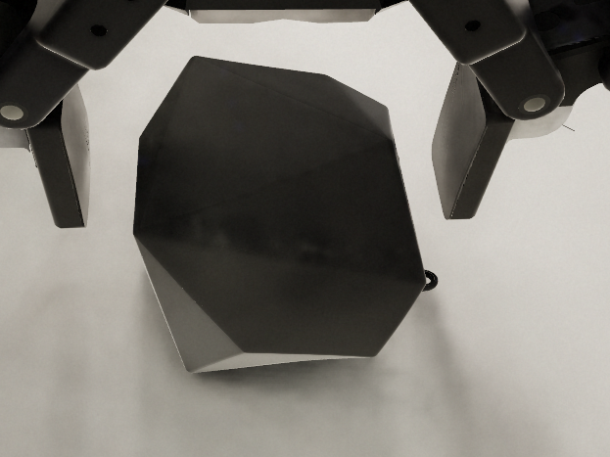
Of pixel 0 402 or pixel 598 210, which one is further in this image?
pixel 598 210

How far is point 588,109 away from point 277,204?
0.13 m

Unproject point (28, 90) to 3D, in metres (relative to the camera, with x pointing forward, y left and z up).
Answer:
(0.147, 0.048, 0.024)

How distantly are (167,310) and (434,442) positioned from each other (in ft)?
0.23

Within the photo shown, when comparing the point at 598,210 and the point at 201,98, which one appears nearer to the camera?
the point at 201,98

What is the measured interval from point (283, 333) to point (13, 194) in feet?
0.32

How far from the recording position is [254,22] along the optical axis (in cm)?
14.3

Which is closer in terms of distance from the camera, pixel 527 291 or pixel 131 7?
pixel 131 7

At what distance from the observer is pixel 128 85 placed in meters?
0.25

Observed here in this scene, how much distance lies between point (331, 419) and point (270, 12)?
100mm

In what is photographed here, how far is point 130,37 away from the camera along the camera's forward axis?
134 mm

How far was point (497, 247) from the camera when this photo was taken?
0.23 meters

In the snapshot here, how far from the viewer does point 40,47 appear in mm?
138

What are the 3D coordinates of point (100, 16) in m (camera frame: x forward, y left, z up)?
(0.129, 0.031, 0.032)

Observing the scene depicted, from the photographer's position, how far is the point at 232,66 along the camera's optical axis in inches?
7.49

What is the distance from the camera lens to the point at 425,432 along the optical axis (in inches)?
7.87

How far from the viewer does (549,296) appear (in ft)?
0.73
